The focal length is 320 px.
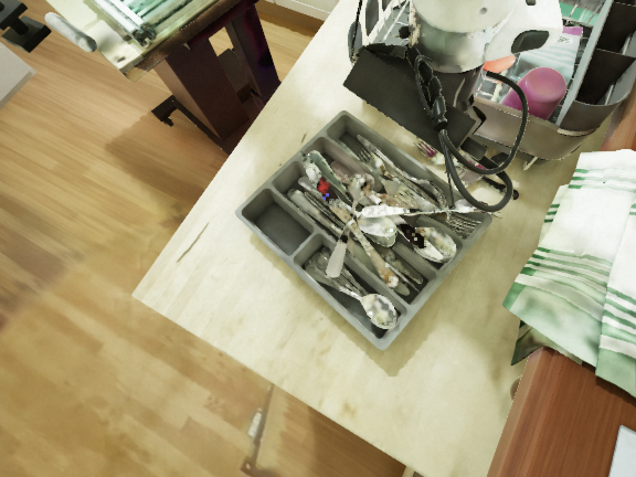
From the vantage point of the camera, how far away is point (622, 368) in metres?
0.27

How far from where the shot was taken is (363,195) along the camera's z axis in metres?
0.49

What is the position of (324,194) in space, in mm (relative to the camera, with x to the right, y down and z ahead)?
(14, -65, 476)

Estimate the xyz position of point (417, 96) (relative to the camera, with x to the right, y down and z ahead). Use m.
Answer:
(0.096, -0.132, 0.291)

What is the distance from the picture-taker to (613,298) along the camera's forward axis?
0.928 ft

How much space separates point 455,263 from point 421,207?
0.11 m

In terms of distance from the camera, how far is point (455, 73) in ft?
0.96

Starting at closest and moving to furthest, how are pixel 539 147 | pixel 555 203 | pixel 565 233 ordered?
pixel 565 233 < pixel 555 203 < pixel 539 147

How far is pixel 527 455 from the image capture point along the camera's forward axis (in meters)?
0.27

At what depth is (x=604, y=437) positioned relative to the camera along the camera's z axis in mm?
264

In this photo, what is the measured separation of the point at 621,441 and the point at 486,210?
0.24 meters

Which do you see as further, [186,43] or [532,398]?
[186,43]

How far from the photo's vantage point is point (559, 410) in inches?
10.86

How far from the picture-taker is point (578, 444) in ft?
0.87

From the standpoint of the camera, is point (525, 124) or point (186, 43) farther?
point (186, 43)

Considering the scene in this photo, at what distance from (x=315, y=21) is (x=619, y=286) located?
2044 millimetres

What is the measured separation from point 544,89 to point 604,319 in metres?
0.30

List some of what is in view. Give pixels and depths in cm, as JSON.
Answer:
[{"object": "teaspoon", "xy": [370, 305], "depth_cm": 45.4}, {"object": "grey rack", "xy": [592, 97], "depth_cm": 44.3}]
